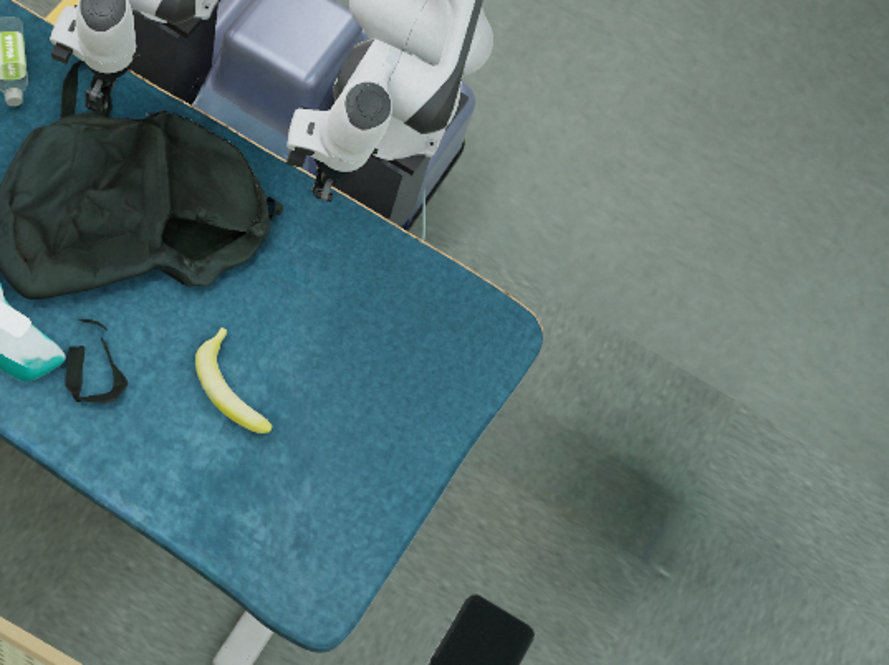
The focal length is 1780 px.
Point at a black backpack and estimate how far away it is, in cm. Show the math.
Pixel: (136, 222)
Edge pixels: (14, 155), (221, 273)
Size in the image = sqrt((221 - 14)^2 + (273 - 155)^2) = 238 px
Physical size ≈ 41.9 cm
Distance = focal length * physical size / size in the image = 1780 * 41.9 / 238 = 313.4 cm
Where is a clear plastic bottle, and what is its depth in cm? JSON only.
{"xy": [15, 73], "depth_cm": 317.5}
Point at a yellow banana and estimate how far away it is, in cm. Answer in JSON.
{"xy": [216, 386], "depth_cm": 296.6}
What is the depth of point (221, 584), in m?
2.84
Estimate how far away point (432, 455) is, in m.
3.00
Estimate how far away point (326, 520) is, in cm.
291.6
